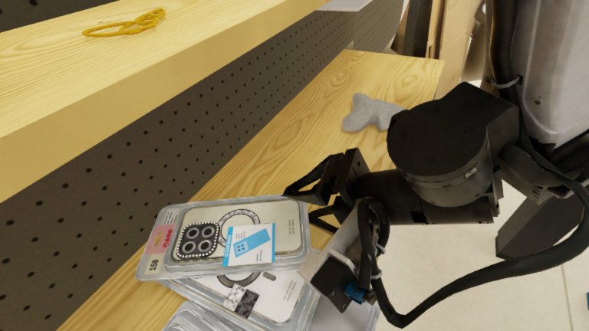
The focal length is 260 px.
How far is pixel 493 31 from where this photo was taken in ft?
0.438

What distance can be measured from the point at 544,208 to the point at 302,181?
0.384 meters

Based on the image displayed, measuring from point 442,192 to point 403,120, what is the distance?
0.182ft

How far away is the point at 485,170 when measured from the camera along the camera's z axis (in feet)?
0.534

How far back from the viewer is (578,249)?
0.449 feet

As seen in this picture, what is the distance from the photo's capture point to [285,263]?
0.286m

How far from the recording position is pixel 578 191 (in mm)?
161

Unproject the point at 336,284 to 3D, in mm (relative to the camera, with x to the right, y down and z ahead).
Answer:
(34, 96, 206)

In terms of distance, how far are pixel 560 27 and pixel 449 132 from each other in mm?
65

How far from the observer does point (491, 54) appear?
0.473 ft

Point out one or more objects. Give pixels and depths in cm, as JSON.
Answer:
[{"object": "grey cloth", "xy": [358, 118], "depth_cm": 49.3}, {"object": "yellow rubber bands", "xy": [143, 21], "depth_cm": 14.6}, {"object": "clear pack", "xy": [206, 252], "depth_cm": 29.2}]

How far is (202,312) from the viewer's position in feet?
0.888

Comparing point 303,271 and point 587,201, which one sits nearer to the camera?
point 587,201

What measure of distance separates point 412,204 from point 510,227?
0.392m

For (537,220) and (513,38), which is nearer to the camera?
(513,38)

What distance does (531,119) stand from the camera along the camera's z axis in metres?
0.164

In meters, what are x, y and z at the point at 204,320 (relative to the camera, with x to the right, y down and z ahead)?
(-0.092, 0.159, 0.264)

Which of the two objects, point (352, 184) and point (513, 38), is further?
point (352, 184)
